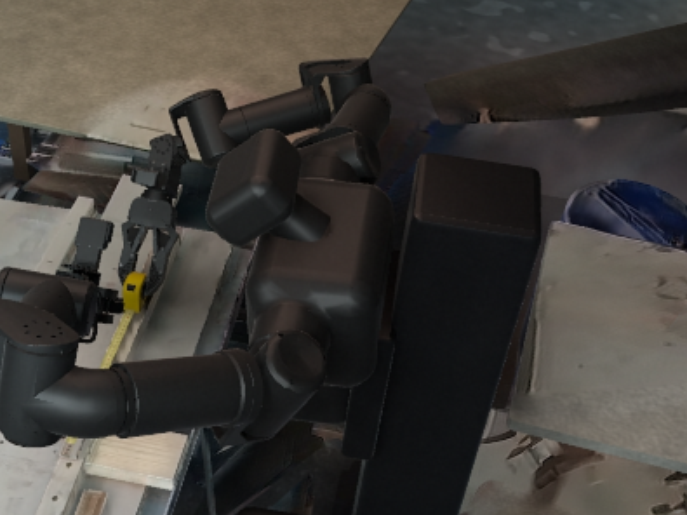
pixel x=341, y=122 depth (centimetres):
169
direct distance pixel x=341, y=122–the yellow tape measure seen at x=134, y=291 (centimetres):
47
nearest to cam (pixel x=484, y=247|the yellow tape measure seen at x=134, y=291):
pixel x=484, y=247
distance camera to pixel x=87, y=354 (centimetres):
182
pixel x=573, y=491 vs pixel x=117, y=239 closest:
pixel x=117, y=239
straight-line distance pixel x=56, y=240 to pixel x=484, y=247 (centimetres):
97
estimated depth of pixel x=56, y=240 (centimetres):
199
